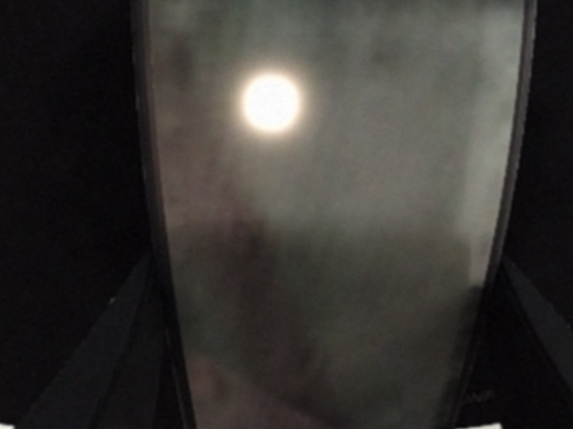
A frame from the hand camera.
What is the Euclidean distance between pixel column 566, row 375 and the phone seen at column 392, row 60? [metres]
I get 0.065 m.
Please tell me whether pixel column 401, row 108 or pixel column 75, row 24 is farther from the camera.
The farther one is pixel column 75, row 24.
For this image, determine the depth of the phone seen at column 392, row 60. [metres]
The phone seen at column 392, row 60 sits about 0.083 m away.
